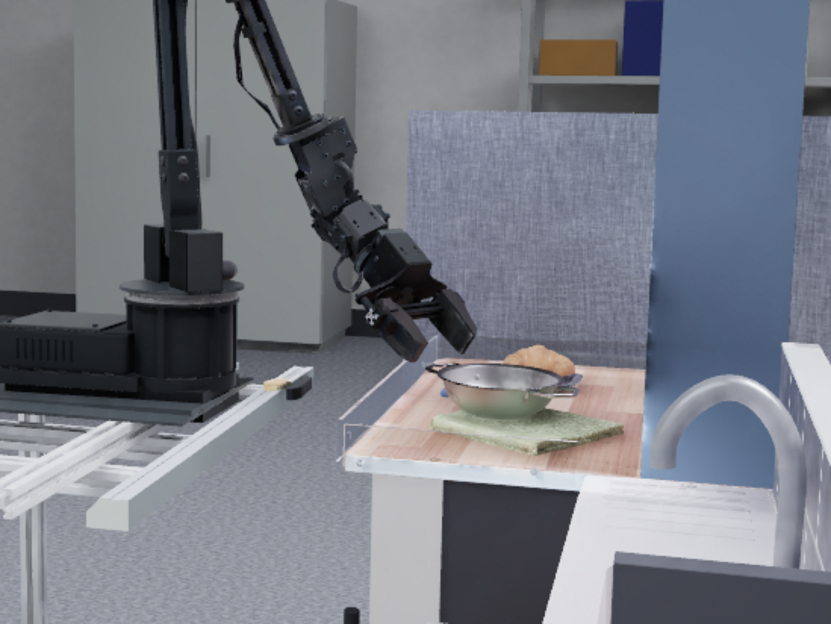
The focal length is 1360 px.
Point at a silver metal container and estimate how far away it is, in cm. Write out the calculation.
Location: (506, 394)
Endpoints: (446, 391), (579, 391)
Size in pixels = 579 - 446 = 133 px
True size ≈ 10.0 cm
Depth = focal length × true size / size in pixels = 1360 × 10.0 / 133 = 102.3 cm
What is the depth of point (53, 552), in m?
2.581
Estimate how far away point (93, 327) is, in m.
1.116
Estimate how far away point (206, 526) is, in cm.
275.2
